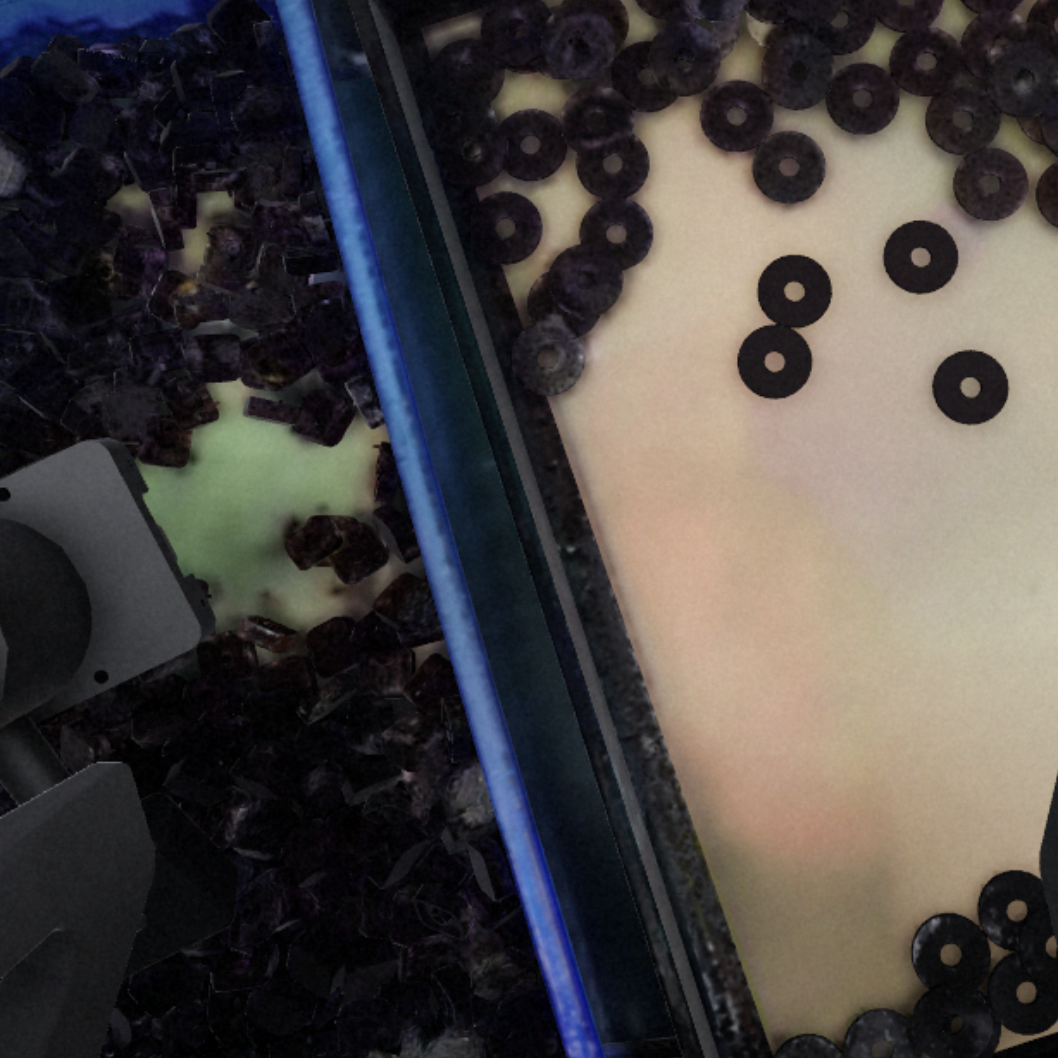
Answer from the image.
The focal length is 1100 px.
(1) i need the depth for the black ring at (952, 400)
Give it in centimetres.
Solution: 42.5 cm
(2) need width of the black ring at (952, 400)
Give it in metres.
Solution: 0.029 m
